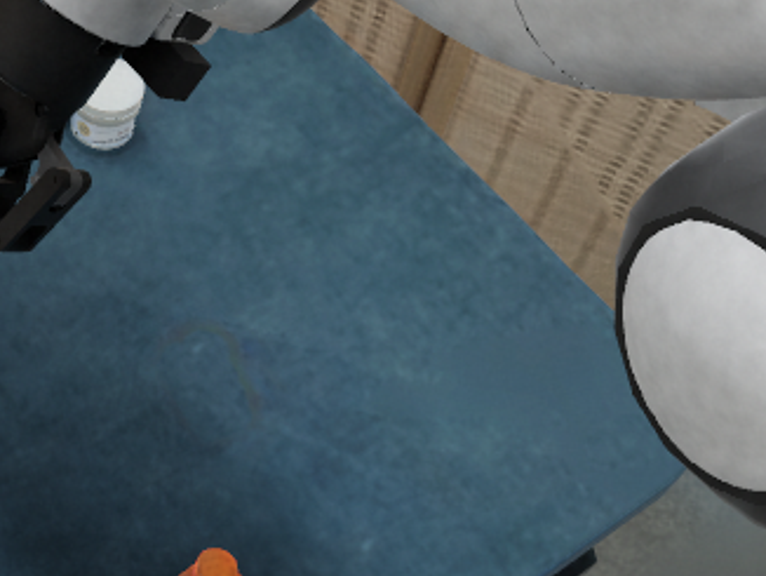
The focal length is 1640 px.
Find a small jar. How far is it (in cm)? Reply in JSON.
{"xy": [118, 128], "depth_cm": 121.2}
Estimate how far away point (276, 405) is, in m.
1.129
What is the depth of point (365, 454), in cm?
111.9
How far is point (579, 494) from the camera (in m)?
1.132
